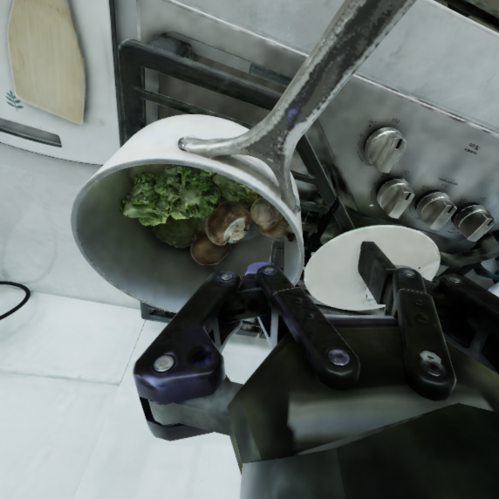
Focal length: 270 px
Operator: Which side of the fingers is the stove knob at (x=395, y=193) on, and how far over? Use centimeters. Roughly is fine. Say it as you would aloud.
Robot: right by twelve centimetres
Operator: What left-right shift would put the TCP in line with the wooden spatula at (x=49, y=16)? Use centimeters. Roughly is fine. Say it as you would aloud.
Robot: left by twenty-three centimetres
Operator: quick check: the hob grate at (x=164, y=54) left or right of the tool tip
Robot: left
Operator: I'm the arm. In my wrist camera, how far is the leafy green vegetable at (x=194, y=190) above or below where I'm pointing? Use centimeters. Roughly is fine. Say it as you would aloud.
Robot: up by one centimetre
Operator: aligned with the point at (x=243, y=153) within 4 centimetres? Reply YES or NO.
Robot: NO
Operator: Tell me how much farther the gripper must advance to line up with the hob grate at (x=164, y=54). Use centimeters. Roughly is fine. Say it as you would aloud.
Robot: thirteen centimetres
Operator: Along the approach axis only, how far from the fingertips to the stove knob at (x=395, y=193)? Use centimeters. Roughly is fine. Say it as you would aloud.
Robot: seventeen centimetres
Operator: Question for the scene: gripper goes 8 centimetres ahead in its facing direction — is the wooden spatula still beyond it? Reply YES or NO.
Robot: YES
